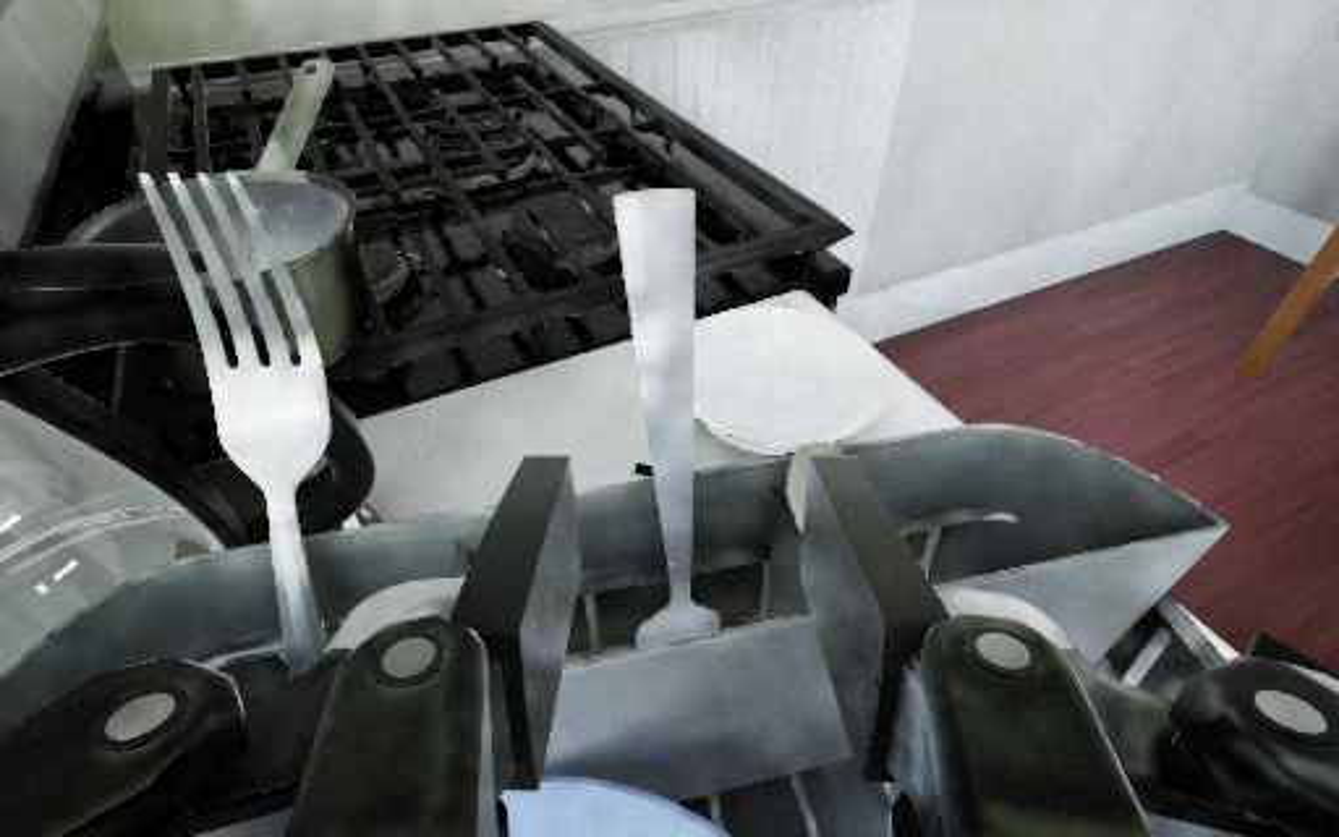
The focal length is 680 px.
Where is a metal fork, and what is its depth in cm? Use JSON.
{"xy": [249, 406], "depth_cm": 16.8}
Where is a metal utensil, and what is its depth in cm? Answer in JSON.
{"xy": [649, 270], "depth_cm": 16.5}
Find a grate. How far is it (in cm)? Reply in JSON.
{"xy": [171, 77], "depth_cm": 86.4}
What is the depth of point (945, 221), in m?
1.849
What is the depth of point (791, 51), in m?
1.343
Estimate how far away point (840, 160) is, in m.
1.564
